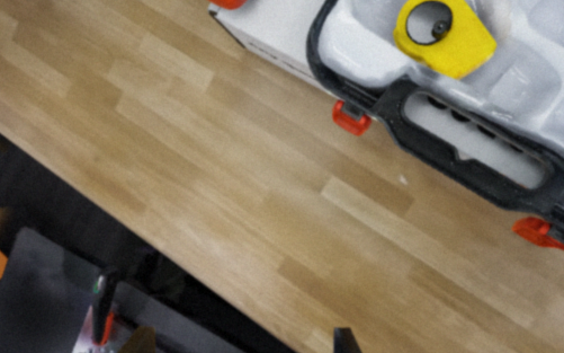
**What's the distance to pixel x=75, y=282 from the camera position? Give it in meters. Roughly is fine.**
0.51

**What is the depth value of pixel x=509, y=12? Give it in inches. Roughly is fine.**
10

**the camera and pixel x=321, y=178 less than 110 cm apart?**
yes

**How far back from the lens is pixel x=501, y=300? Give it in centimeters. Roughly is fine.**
41

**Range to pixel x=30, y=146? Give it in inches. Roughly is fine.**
21

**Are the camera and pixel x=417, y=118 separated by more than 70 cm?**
no

